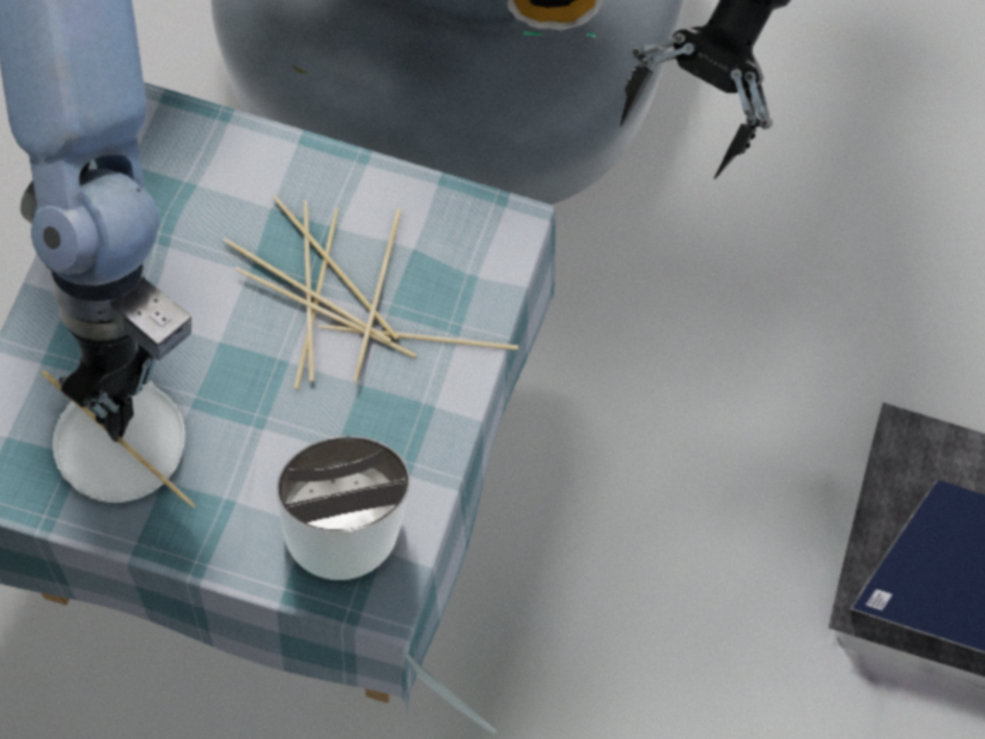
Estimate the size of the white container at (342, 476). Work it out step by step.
Physical span ≈ 13.5 cm
Edges: (343, 436), (343, 579)
Span in the image = 579 − 436 = 143 px
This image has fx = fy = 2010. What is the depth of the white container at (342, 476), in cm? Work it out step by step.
Depth = focal length × physical span ÷ span in the image = 2010 × 13.5 ÷ 143 = 189.8 cm
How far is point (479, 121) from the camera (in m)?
2.331
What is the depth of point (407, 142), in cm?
235.1
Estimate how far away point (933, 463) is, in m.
2.458
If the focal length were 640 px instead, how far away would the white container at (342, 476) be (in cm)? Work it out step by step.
Depth = focal length × physical span ÷ span in the image = 640 × 13.5 ÷ 143 = 60.4 cm
